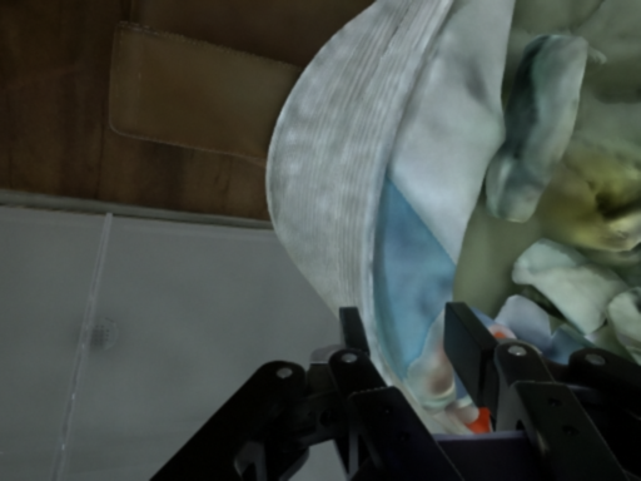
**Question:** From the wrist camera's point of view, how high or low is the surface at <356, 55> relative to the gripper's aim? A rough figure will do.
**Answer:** Up by 0.13 m

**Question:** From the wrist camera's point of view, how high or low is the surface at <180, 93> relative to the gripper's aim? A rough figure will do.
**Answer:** Up by 0.11 m

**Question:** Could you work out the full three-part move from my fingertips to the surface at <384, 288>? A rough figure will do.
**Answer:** Left by 0.00 m, then up by 0.01 m, then forward by 0.02 m

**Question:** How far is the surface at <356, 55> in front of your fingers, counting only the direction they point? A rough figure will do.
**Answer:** Around 0.18 m

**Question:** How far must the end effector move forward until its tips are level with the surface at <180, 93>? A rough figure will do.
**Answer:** Around 0.30 m

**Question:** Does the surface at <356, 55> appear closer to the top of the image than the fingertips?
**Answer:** Yes

